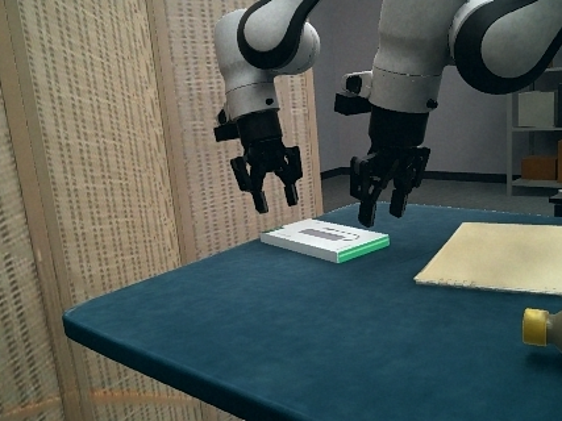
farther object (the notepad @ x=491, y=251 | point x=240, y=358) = notepad @ x=491, y=251
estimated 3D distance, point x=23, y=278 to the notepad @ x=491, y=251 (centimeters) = 68
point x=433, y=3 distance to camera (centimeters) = 65
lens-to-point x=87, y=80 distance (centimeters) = 101
